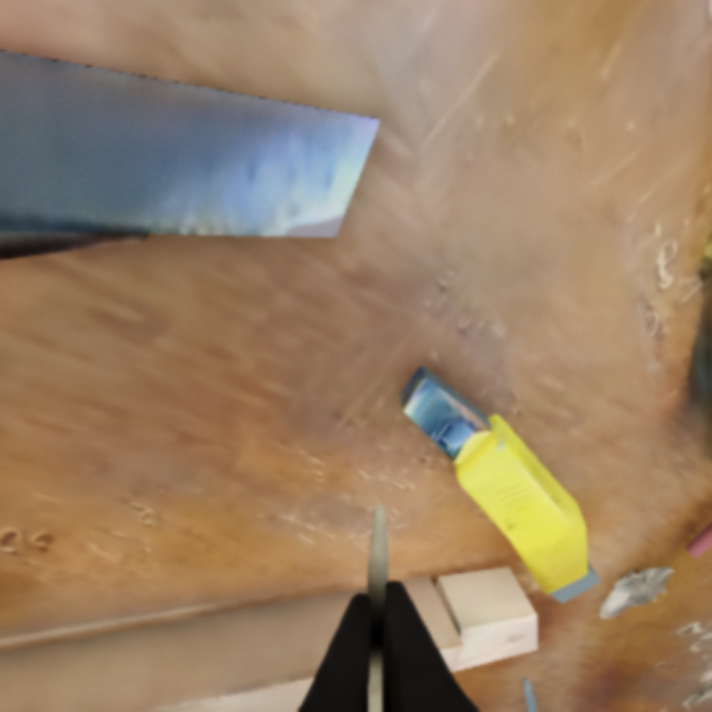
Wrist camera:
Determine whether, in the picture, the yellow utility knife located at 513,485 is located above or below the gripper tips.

The yellow utility knife located at 513,485 appears above the gripper tips in the picture.

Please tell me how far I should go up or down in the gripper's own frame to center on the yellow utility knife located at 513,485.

In the gripper's frame, the vertical correction needed to align with the yellow utility knife located at 513,485 is 1.7 inches down.

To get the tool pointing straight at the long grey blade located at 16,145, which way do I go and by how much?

I'd say 3.0 inches to the left and 3.3 inches up.

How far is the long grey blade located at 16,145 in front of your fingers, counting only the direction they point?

About 1.9 inches.

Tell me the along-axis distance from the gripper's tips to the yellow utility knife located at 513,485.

About 4.0 inches, forward only.

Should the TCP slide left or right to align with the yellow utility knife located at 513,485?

Right, judging by the image.

